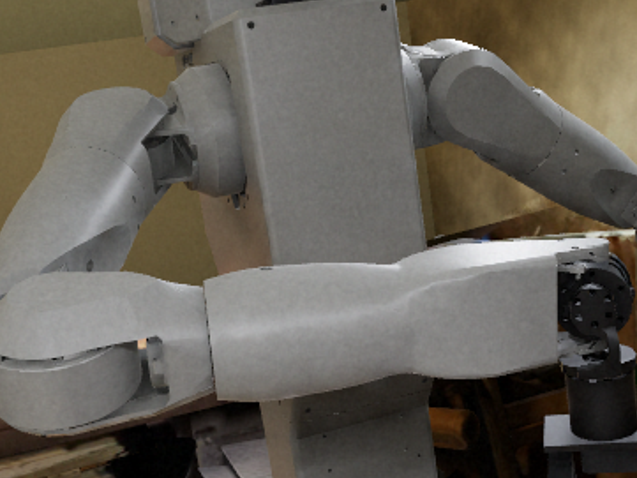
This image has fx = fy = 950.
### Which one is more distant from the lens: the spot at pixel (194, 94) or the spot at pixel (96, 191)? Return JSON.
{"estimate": "spot at pixel (194, 94)"}

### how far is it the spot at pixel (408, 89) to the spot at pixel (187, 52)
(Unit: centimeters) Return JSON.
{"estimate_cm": 31.0}

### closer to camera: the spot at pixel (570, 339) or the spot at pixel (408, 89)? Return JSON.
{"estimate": "spot at pixel (570, 339)"}

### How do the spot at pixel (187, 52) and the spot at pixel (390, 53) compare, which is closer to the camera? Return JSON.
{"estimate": "spot at pixel (390, 53)"}

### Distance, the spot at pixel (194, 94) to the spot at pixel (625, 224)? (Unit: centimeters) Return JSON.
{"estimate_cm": 67.5}

